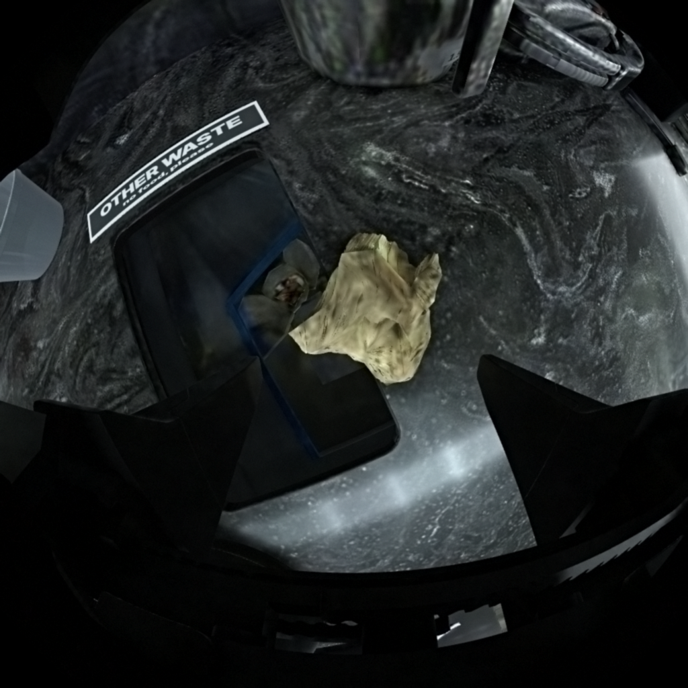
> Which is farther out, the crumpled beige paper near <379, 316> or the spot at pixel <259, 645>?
The crumpled beige paper near <379, 316>.
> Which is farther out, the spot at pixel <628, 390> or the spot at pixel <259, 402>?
The spot at pixel <259, 402>.
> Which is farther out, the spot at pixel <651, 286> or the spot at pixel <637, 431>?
The spot at pixel <651, 286>.
